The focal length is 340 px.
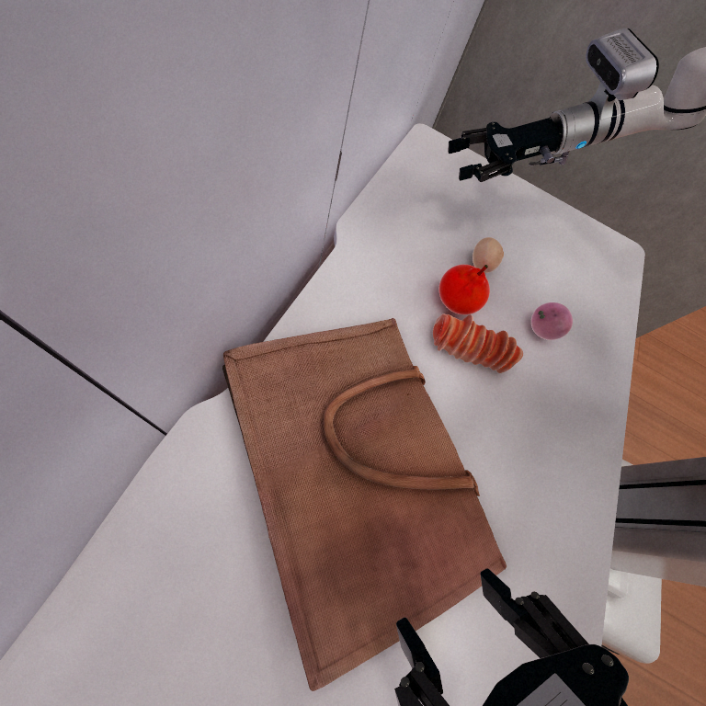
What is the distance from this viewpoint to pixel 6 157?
0.13 m

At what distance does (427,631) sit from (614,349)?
0.57 metres

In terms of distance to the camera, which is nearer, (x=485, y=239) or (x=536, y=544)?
(x=536, y=544)

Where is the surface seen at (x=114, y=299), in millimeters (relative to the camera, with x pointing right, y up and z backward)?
(-157, 35, -225)

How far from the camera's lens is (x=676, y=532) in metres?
0.64

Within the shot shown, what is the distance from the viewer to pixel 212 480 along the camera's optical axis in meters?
0.41

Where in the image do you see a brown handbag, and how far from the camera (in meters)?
(392,467), 0.439 meters

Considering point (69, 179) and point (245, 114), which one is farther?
point (245, 114)

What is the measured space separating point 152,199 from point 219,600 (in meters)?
0.39

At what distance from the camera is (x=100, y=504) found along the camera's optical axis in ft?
1.15

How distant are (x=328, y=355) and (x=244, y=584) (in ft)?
0.94

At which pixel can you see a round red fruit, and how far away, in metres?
(456, 284), 0.539 metres

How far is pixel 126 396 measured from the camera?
0.983 feet

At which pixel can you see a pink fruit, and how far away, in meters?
[552, 324], 0.557 meters

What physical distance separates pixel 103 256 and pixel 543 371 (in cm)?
61.3

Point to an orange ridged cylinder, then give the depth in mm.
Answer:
(472, 342), 528 mm

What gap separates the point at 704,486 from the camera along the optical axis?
0.63 m

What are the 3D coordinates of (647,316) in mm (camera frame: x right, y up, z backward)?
(1177, 145, -1369)

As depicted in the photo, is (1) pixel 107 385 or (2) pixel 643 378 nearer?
(1) pixel 107 385

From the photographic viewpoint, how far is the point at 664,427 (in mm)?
1527

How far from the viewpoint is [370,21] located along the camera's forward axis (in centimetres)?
34.6
